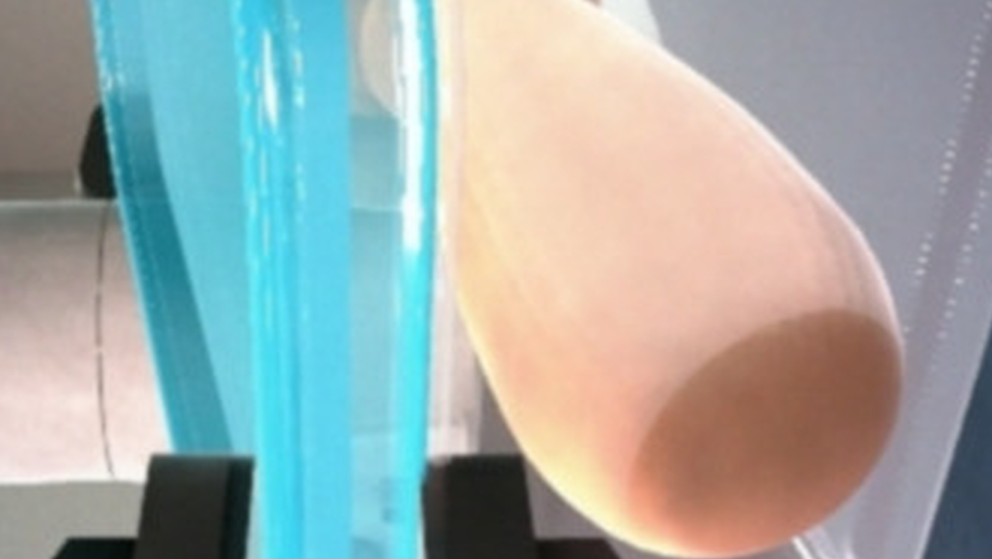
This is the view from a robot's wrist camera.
**Question:** Would you mind estimating how wide the light orange toy hammer @ (765, 398) is? Reply in plain English.
**Answer:** Around 2.3 cm, I'd say.

**Question:** What's the depth of the light orange toy hammer @ (765, 398) in this frame? Reply in plain English.
**Answer:** It's roughly 11.5 cm from the lens.

